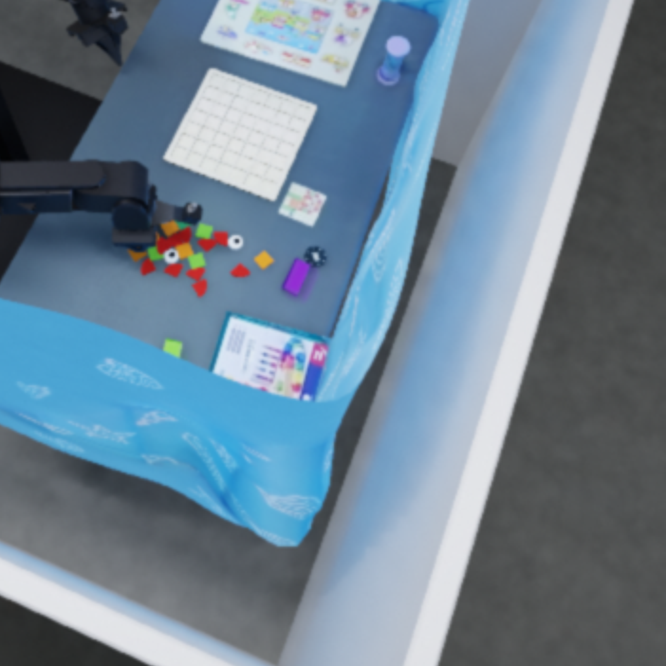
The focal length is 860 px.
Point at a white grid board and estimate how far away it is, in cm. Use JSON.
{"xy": [238, 137], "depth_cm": 158.8}
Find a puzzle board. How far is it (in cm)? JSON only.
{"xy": [300, 27], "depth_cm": 168.6}
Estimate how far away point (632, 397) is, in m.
2.170
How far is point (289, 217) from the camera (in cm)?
152.9
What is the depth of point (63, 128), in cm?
217.0
